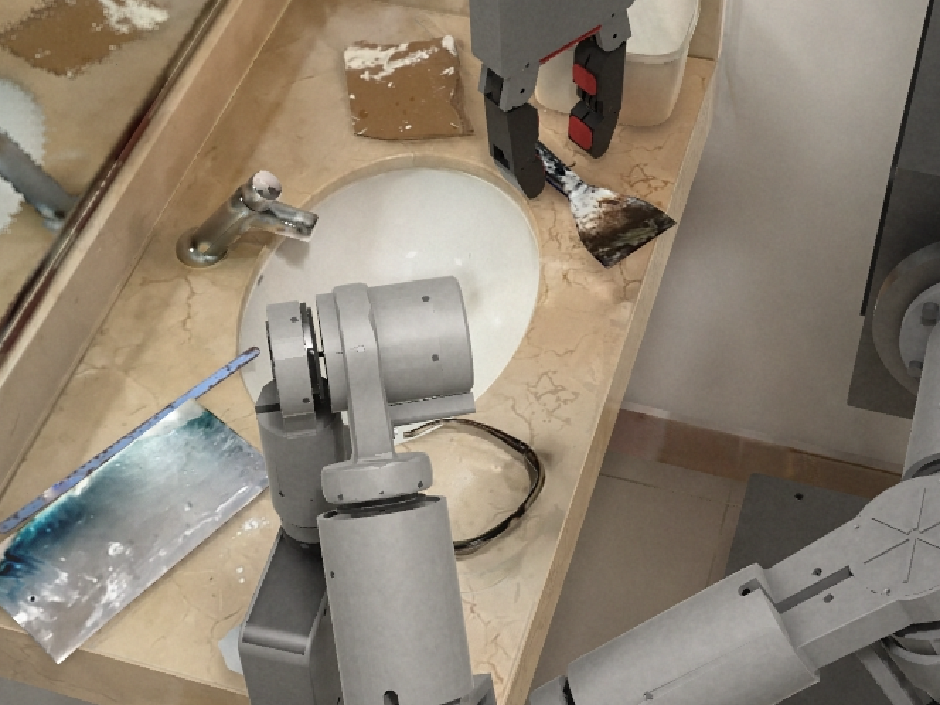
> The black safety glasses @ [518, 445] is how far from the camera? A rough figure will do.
1.6 m
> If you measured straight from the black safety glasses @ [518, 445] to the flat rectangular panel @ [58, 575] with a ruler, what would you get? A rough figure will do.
0.4 m
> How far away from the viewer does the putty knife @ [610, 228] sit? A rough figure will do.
1.8 m
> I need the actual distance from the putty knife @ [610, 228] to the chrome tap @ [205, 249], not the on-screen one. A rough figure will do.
0.4 m
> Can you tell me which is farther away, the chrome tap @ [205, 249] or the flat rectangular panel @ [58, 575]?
the chrome tap
